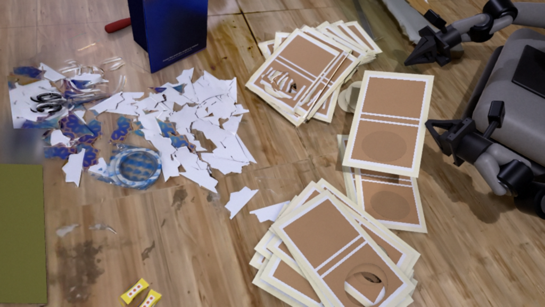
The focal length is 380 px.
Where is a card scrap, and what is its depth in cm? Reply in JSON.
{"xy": [19, 92], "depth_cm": 93.0}
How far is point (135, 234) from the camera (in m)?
0.77
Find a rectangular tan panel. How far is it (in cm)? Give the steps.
Pixel: (379, 148)
Endpoints: (361, 146), (406, 146)
Size in the image = 406 − 361 = 45 px
Real size ≈ 9.6 cm
Distance from the camera = focal length × real size ÷ size in the image = 380 × 9.6 ÷ 45 = 81.1 cm
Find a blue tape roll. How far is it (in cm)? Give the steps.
Pixel: (140, 176)
Endpoints: (108, 162), (160, 173)
Size in the image = √((160 − 108)² + (173 − 162)²) = 53 px
Real size ≈ 12.2 cm
Distance from the camera = focal length × real size ÷ size in the image = 380 × 12.2 ÷ 53 = 87.5 cm
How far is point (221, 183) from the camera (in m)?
0.87
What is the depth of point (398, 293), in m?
0.73
